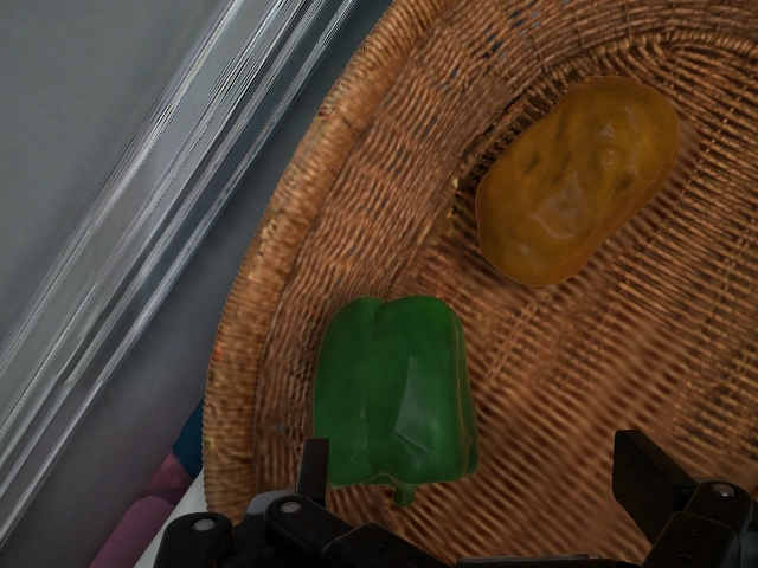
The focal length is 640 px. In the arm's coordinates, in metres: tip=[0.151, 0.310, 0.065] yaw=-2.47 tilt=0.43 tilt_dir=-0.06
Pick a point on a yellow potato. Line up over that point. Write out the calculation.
Yellow potato: pixel (615, 159)
Where the gripper would land: (499, 417)
Error right in the image ≈ 0.052 m
Error up in the image ≈ 0.099 m
Image right, in the arm's axes = (cos(yaw), sin(yaw)) = (cos(-2.47), sin(-2.47)) = (-0.783, -0.622)
Image up, in the arm's axes = (-sin(yaw), cos(yaw)) = (0.622, -0.783)
Move = error right * image right + error up * image up = 0.052 * (-0.783, -0.622) + 0.099 * (0.622, -0.783) = (0.021, -0.110) m
New position = tip + move = (0.151, 0.310) + (0.021, -0.110) = (0.172, 0.200) m
Length of the move = sqrt(0.021^2 + (-0.110)^2) = 0.112 m
Lined up before moving (within 0.02 m)? 0.112 >= 0.02, so no
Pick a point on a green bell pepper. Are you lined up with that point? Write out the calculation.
Green bell pepper: pixel (404, 347)
Where the gripper would land: (499, 417)
Error right in the image ≈ -0.028 m
Error up in the image ≈ 0.032 m
Image right, in the arm's axes = (cos(yaw), sin(yaw)) = (cos(-2.47), sin(-2.47)) = (-0.783, -0.622)
Image up, in the arm's axes = (-sin(yaw), cos(yaw)) = (0.622, -0.783)
Move = error right * image right + error up * image up = -0.028 * (-0.783, -0.622) + 0.032 * (0.622, -0.783) = (0.042, -0.008) m
New position = tip + move = (0.151, 0.310) + (0.042, -0.008) = (0.193, 0.302) m
Length of the move = sqrt(0.042^2 + (-0.008)^2) = 0.043 m
Lined up (within 0.02 m)? 0.043 >= 0.02, so no
